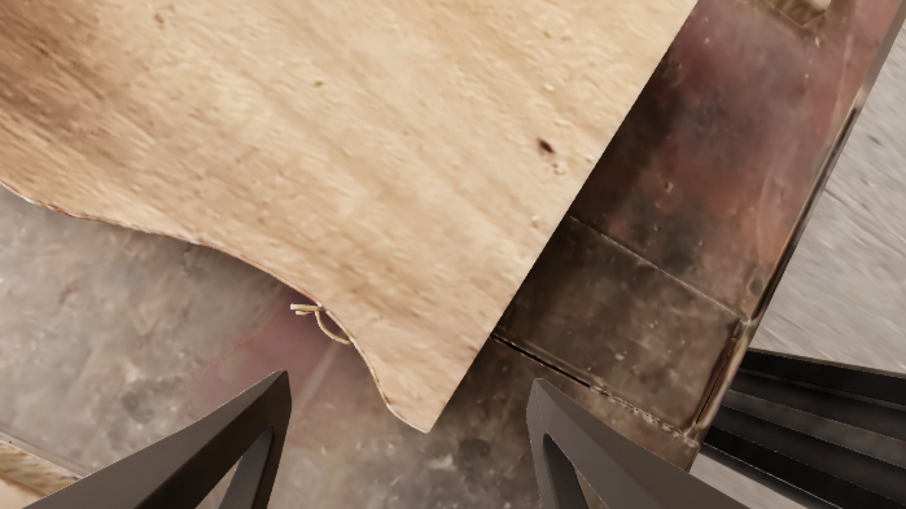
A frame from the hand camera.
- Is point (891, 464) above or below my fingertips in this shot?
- below
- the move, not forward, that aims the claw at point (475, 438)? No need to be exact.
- right 2 cm, down 4 cm
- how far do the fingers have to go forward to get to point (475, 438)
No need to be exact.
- roughly 2 cm
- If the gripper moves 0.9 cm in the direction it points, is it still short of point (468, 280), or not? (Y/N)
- Y
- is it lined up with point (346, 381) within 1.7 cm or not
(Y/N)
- N
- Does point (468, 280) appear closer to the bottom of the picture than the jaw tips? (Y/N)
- N
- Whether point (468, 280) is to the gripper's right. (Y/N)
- Y
